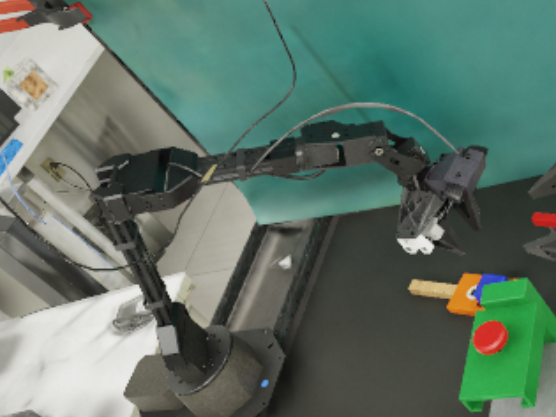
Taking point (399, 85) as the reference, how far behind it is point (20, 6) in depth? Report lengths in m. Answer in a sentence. It's 0.21 m farther away.
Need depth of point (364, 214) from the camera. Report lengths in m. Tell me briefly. About 1.56 m from the camera.
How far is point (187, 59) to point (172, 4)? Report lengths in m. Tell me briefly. About 0.11 m.
